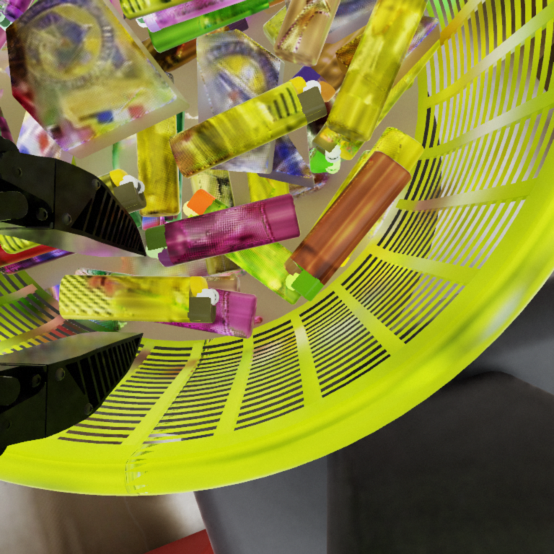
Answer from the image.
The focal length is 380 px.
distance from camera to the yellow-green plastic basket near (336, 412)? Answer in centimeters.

11.7 centimeters

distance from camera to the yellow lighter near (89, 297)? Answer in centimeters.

18.2 centimeters

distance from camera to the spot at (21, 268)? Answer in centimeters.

21.4 centimeters

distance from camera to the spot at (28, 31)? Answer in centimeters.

19.7 centimeters

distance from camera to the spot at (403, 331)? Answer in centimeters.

13.4 centimeters

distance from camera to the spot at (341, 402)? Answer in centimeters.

11.8 centimeters

